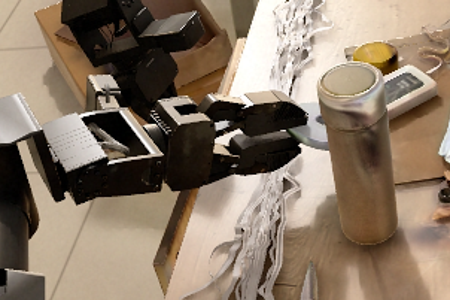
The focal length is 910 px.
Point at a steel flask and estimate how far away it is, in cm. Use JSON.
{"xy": [373, 218], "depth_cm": 93.1}
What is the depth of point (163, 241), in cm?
111.0
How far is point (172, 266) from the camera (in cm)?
110.8
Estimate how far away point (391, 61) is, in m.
1.134
